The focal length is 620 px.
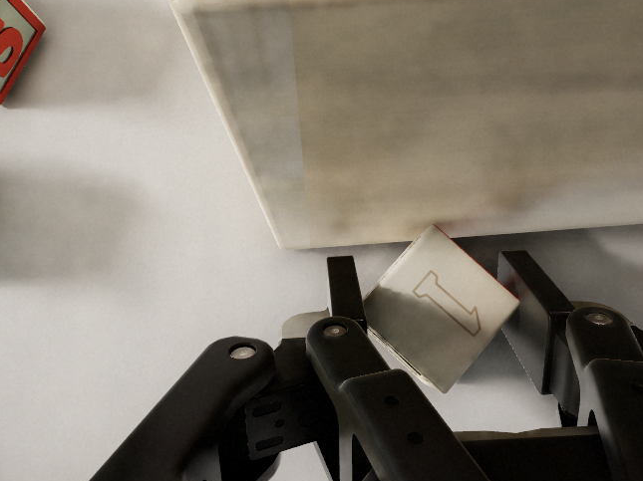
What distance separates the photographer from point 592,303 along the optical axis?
14.4 centimetres

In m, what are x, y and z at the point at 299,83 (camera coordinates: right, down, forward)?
(-0.002, -0.016, 0.064)

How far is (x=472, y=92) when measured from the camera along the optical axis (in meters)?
0.07

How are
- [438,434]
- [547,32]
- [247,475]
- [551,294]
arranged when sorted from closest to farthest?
[547,32] < [438,434] < [247,475] < [551,294]

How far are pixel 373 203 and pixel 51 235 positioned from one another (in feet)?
0.36

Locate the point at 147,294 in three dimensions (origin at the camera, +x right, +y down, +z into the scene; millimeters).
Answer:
(-52, 16, 185)

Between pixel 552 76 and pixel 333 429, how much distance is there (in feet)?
0.28

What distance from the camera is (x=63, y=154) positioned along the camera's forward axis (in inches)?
7.54

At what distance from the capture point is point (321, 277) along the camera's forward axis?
0.19m

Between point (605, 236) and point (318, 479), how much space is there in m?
0.11

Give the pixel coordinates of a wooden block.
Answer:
(418, 297)

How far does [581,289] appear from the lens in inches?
7.32

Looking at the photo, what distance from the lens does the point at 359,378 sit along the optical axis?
10.2 centimetres

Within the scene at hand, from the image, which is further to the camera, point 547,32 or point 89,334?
point 89,334

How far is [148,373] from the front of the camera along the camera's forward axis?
182 millimetres

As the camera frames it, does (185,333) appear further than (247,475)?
Yes

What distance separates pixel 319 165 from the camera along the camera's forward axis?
3.76 inches

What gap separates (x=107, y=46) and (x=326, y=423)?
0.459ft
